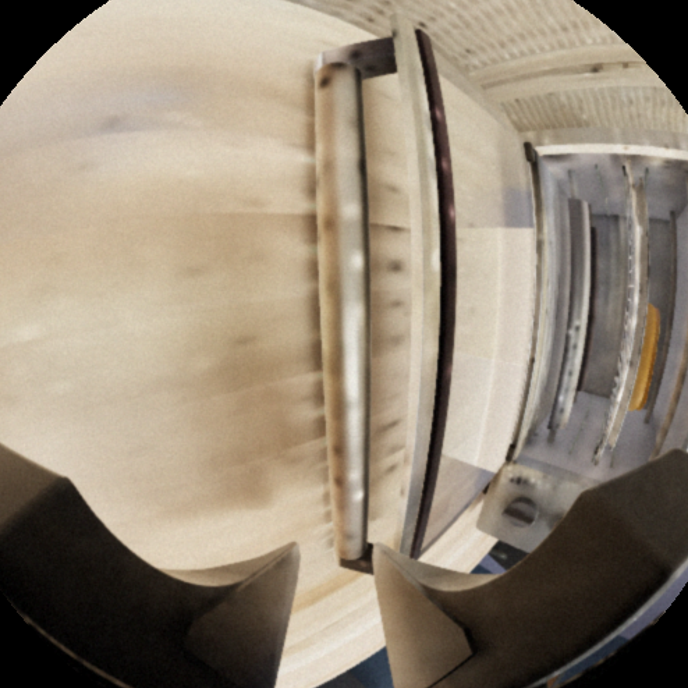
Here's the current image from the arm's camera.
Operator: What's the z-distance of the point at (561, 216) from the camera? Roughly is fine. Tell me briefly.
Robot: It's 24 cm away.
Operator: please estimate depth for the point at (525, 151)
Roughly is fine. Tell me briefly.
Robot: About 16 cm from the camera.
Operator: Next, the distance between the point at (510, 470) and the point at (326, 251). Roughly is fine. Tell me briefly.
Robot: Roughly 27 cm.
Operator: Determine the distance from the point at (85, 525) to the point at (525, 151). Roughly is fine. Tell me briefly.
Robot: Straight line: 28 cm.
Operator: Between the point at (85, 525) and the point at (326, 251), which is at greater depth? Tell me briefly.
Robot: The point at (326, 251) sits farther back.
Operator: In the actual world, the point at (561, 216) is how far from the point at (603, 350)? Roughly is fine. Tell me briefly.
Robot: roughly 24 cm
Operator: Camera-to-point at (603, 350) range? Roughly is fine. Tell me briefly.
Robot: Approximately 33 cm.
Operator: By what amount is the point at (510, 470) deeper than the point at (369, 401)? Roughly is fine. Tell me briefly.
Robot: That's about 12 cm.
